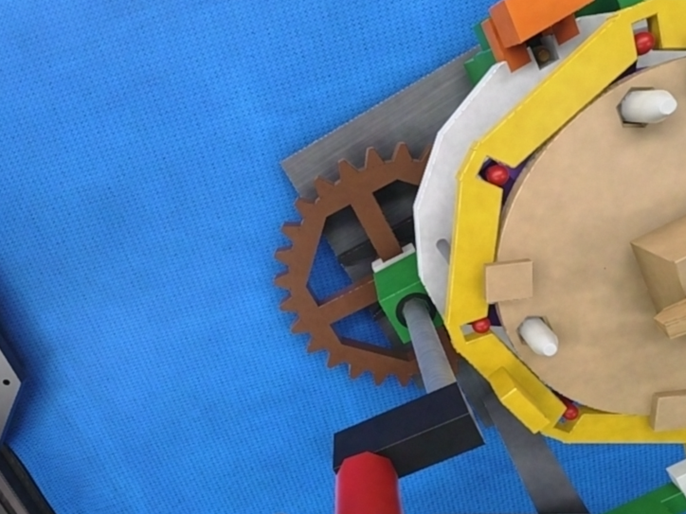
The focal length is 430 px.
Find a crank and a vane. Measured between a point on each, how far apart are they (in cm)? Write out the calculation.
Crank: at (429, 442), depth ≈ 11.6 cm
Vane: at (533, 325), depth ≈ 13.3 cm
Gap across the image ≈ 4.6 cm
Depth gap = 13.3 - 11.6 = 1.7 cm
Distance = √(gap across the image² + depth gap²) = √(4.6² + 1.7²) = 4.9 cm
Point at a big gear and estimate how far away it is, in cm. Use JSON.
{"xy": [365, 207], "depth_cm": 21.3}
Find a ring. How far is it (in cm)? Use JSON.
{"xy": [672, 17], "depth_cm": 11.0}
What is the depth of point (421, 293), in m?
0.184
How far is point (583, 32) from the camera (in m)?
0.145
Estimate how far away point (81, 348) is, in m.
0.266
